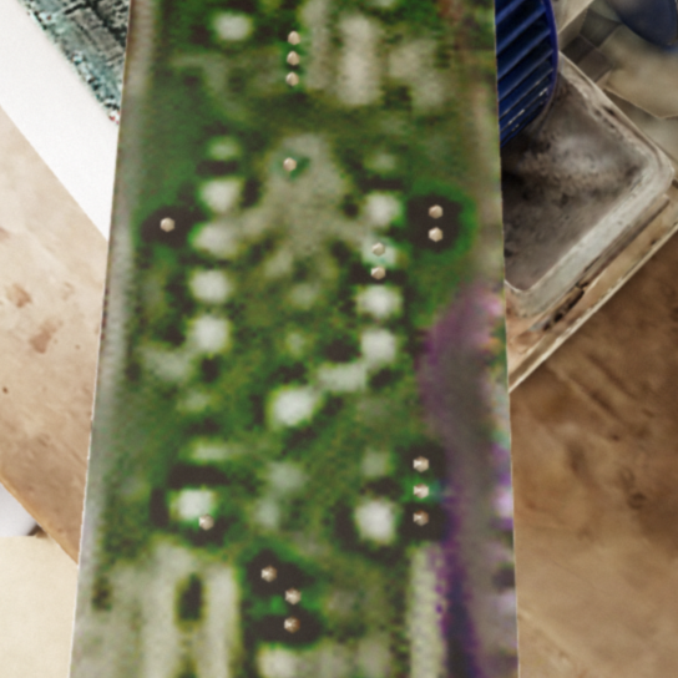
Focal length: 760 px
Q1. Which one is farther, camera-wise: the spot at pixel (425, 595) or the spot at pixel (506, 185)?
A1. The spot at pixel (506, 185) is further.

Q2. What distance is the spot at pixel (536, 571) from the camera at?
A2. The spot at pixel (536, 571) sits about 0.428 m away.

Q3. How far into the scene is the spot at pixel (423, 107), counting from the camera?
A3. Depth: 0.085 m.

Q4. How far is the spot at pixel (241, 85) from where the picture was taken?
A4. Around 0.086 m.

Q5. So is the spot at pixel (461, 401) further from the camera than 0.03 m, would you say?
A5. yes

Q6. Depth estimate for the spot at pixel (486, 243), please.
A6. Roughly 0.081 m from the viewpoint.

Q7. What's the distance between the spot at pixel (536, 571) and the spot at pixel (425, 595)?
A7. The distance is about 0.386 m.

